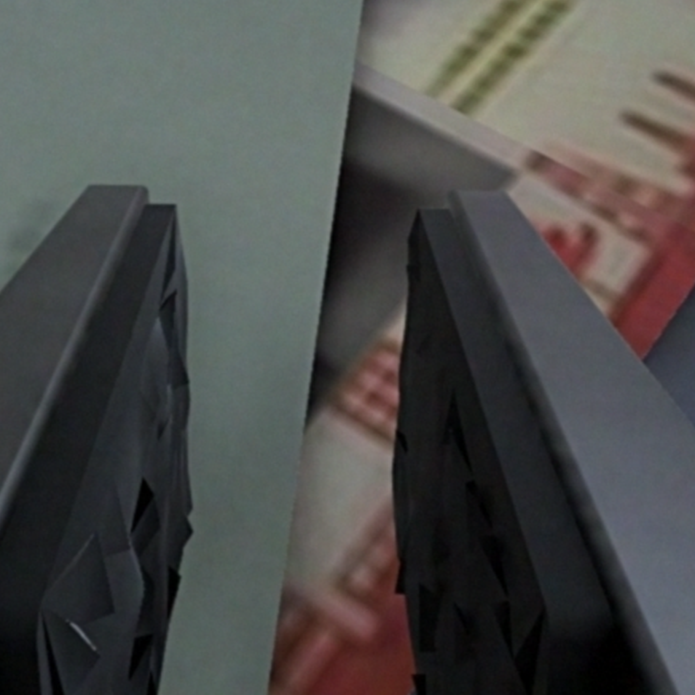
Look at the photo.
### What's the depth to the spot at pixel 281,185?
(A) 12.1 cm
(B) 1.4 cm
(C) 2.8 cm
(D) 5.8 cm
(A) 12.1 cm

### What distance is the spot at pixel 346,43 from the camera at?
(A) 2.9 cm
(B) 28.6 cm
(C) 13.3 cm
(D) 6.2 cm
(C) 13.3 cm

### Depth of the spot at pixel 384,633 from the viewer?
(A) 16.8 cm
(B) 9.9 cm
(B) 9.9 cm

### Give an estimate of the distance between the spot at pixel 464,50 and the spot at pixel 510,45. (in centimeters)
0.6 cm.

